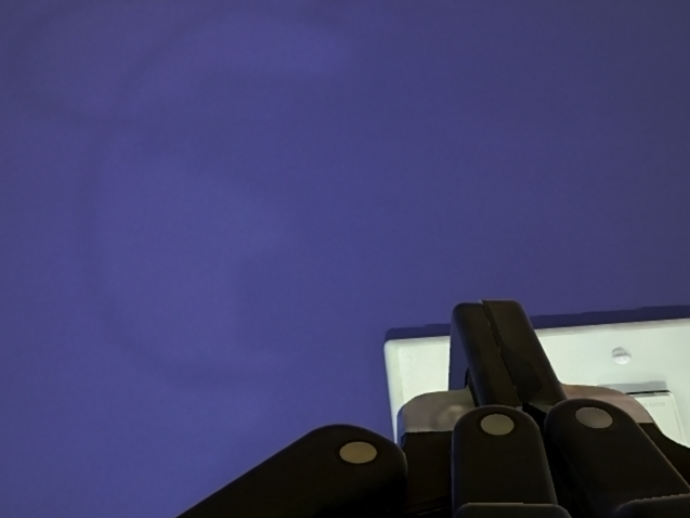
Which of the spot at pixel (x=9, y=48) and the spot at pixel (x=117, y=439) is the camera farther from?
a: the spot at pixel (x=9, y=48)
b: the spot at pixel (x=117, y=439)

a

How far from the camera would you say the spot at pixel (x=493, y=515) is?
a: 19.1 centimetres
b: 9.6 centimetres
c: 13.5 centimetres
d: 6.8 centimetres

b

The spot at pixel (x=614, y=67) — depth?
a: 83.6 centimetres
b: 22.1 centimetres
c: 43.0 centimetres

c

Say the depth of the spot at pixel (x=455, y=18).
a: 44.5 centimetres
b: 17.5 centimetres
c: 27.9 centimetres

a

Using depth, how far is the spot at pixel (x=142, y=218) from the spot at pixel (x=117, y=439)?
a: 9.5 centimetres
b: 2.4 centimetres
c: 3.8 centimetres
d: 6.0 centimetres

a

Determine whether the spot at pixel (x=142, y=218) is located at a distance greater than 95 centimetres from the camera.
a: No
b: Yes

a

